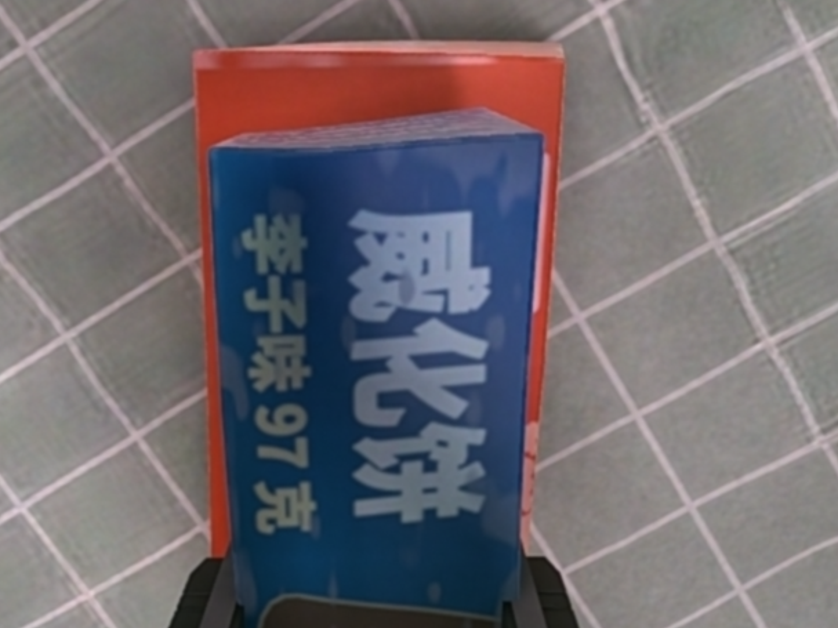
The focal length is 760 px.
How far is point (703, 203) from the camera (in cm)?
22.4
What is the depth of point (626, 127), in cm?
21.9
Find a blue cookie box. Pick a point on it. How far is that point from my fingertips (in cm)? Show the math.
Where the fingertips would meet: at (376, 582), depth ≈ 15.7 cm
Blue cookie box: at (349, 456), depth ≈ 12.8 cm
Ahead = object depth - fingertip depth = 12.8 - 15.7 = -2.9 cm
Right of the fingertips ≈ -0.4 cm
Down from the fingertips ≈ -3.4 cm
Total distance = sqrt(ahead^2 + right^2 + down^2) = sqrt((-2.9)^2 + (-0.4)^2 + (-3.4)^2) = 4.5 cm
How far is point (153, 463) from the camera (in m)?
0.243
